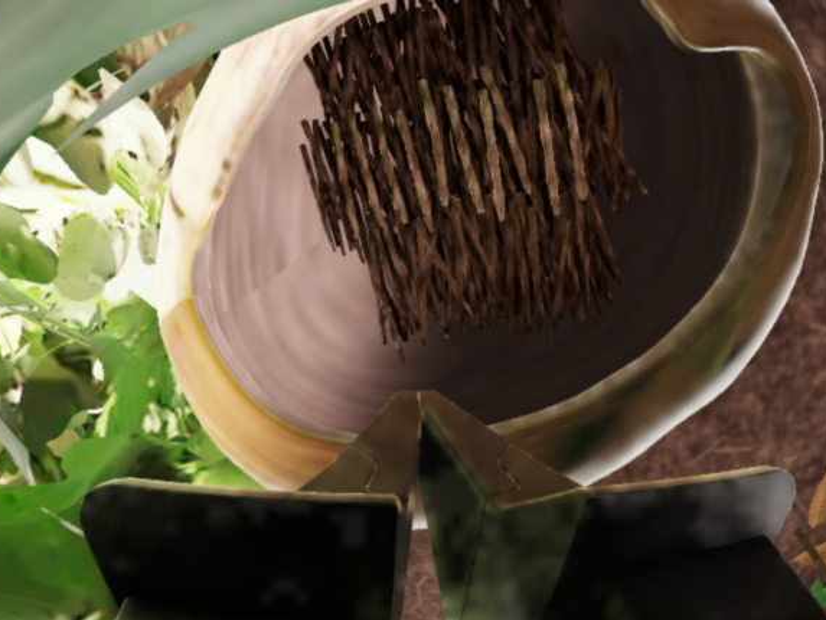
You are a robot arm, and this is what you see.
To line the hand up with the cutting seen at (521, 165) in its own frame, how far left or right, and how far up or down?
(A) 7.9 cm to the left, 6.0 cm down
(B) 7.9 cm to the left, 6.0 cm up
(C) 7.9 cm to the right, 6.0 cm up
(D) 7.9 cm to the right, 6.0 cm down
(C) 7.9 cm to the right, 6.0 cm up
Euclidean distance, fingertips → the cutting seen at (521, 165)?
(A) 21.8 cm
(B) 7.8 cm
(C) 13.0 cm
(A) 21.8 cm
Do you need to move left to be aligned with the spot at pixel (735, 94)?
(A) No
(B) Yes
(A) No
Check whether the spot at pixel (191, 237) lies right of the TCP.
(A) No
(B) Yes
(A) No
